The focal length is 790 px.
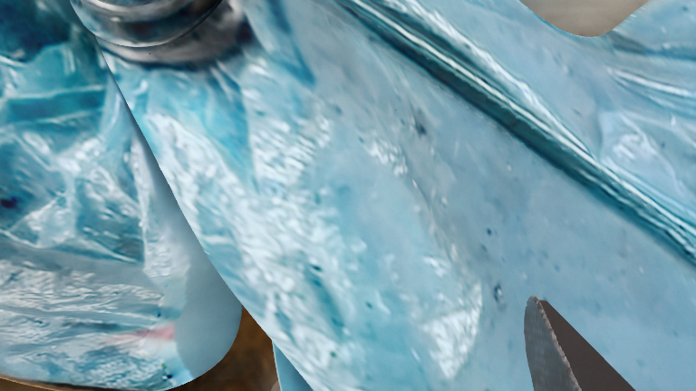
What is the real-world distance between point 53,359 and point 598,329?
202mm

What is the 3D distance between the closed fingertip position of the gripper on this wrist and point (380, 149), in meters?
0.107

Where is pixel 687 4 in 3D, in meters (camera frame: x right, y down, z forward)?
(0.105, -0.059, 0.245)

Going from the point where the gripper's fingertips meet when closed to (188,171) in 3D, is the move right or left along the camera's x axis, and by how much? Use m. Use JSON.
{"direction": "left", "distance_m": 0.030}

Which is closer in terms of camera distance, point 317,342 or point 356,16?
point 317,342

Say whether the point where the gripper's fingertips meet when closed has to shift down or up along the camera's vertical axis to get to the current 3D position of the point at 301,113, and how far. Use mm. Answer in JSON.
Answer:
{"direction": "up", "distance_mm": 34}

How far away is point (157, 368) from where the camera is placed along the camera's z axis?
0.992 feet

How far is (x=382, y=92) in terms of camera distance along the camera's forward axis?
0.214 meters

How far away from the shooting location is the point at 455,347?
7.42 inches

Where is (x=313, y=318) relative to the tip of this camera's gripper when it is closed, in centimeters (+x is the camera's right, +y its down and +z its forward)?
(0.3, 1.7, 9.0)

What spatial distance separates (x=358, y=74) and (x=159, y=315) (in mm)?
124

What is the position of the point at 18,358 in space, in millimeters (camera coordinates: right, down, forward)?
(-124, 62, 299)

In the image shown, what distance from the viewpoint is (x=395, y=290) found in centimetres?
19.1

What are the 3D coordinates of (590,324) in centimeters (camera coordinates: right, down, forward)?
(6.3, 3.4, 20.6)

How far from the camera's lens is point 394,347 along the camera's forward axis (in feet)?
0.610

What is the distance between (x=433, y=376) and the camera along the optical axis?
18.4 centimetres

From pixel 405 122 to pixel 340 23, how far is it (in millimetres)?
35

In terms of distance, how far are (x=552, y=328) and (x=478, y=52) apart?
14.9 centimetres

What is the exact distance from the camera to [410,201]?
0.660 ft

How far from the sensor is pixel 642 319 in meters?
0.210

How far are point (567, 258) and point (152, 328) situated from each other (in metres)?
0.154

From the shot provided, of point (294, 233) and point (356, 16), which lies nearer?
point (294, 233)

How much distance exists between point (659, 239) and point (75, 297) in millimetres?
182

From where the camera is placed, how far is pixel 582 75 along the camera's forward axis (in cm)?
23.0
